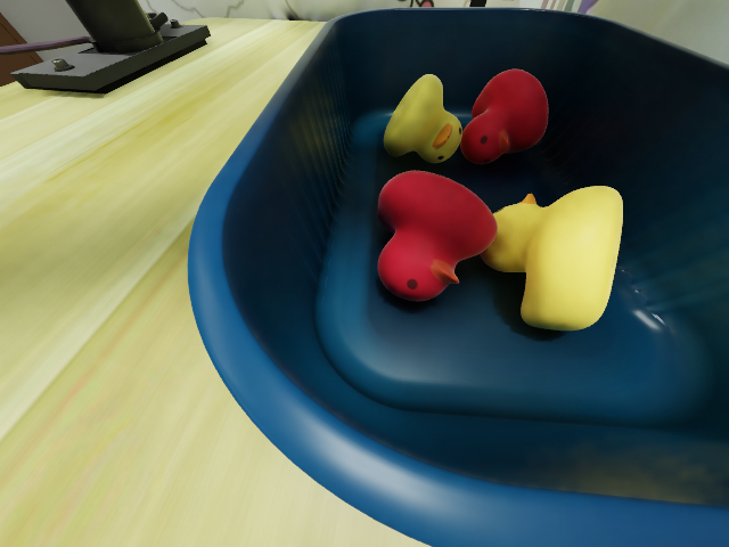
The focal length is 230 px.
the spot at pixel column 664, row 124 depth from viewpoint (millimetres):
95
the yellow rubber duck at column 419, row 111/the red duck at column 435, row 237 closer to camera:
red duck
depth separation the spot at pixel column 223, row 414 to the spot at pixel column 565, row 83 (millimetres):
70
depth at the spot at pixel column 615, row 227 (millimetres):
62
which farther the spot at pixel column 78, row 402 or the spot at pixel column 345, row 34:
spot at pixel column 345, row 34
